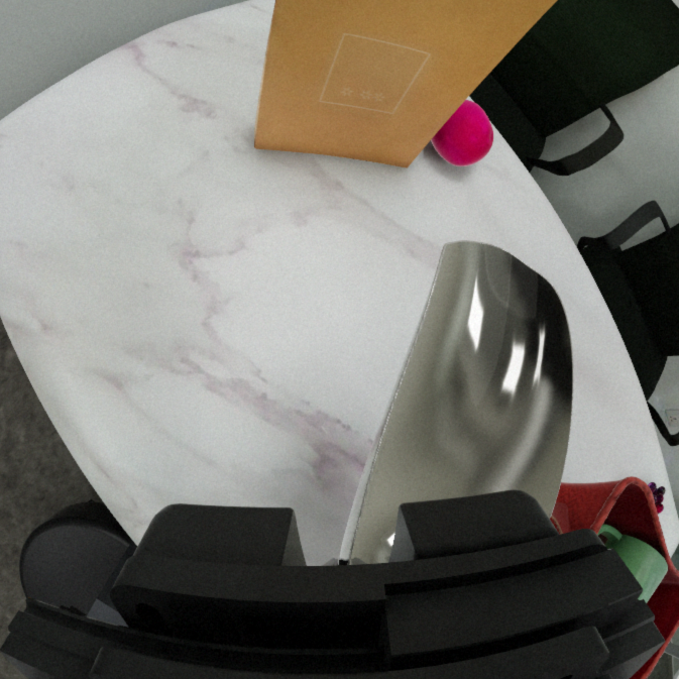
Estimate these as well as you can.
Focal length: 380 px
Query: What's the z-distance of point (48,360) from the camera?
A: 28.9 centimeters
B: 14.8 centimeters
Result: A
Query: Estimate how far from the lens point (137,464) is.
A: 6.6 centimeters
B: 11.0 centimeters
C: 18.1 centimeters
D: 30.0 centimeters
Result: D
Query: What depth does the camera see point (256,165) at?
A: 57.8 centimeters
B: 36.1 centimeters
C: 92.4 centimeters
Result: B
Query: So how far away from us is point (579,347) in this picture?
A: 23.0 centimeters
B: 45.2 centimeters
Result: B
